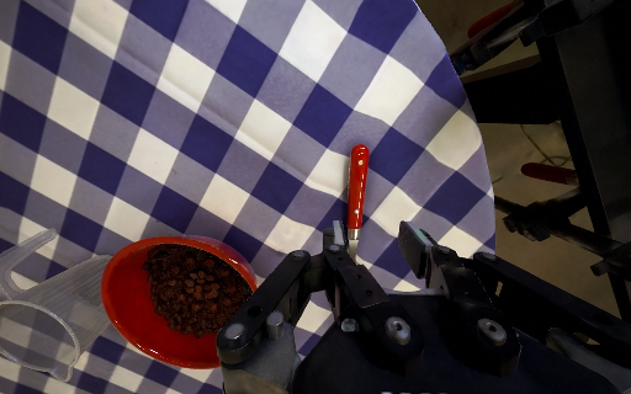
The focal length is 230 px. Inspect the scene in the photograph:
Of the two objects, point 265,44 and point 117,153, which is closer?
point 265,44

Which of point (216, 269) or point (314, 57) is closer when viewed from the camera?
point (314, 57)

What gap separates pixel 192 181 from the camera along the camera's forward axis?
0.242 metres

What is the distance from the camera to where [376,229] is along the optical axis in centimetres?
25.3

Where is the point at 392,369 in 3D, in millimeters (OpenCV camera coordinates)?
(20, 45, 61)

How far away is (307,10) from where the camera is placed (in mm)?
191

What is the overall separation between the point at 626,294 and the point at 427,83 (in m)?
0.292

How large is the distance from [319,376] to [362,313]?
0.81 inches

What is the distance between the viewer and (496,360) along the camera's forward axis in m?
0.058

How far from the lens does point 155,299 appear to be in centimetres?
26.4

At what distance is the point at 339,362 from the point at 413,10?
0.244m

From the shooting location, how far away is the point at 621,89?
174mm

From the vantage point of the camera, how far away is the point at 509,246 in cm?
108.0

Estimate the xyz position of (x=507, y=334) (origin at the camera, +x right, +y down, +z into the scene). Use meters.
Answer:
(0.052, 0.037, 0.063)

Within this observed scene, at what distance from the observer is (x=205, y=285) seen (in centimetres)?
25.8

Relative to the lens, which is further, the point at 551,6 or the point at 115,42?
the point at 115,42

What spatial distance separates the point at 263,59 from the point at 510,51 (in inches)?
41.31
